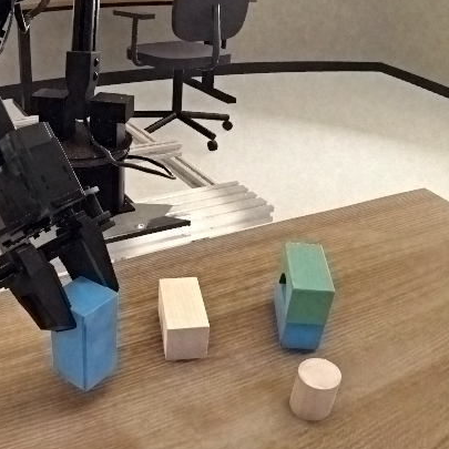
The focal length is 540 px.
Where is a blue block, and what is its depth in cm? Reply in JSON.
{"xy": [73, 353], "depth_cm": 31.2}
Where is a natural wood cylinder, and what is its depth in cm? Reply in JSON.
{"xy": [305, 394], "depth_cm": 32.4}
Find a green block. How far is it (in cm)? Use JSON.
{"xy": [312, 303], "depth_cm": 35.7}
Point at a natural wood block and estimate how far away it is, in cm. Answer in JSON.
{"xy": [185, 324], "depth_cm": 36.4}
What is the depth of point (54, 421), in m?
0.327
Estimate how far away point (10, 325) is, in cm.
40.2
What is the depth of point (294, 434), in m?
0.325
